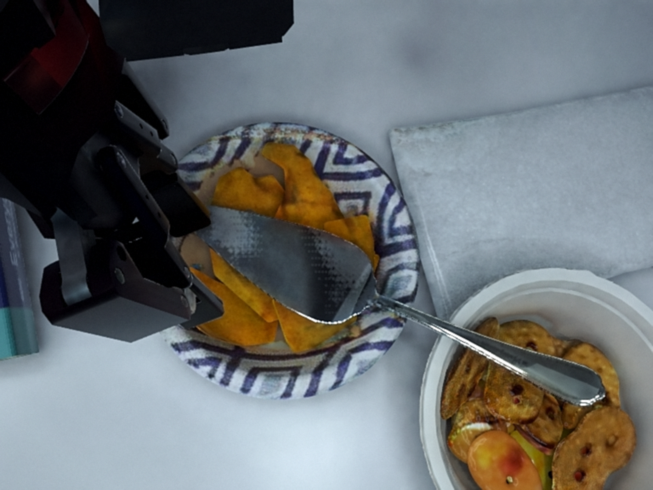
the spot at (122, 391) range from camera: 368 millimeters
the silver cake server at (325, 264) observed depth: 369 millimeters
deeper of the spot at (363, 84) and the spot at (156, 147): The spot at (363, 84)
